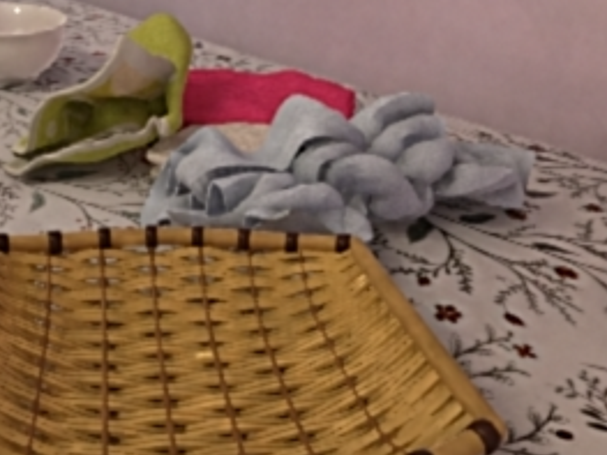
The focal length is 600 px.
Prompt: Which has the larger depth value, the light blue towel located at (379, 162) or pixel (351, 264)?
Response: the light blue towel located at (379, 162)

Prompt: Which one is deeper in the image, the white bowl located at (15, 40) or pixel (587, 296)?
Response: the white bowl located at (15, 40)

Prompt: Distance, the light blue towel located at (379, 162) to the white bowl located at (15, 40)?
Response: 37.3 cm

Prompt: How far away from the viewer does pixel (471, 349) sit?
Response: 33.5 cm

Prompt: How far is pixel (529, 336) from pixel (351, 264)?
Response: 12.0 cm

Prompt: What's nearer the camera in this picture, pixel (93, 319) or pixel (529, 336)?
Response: pixel (93, 319)

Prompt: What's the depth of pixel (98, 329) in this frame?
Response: 29.5 cm

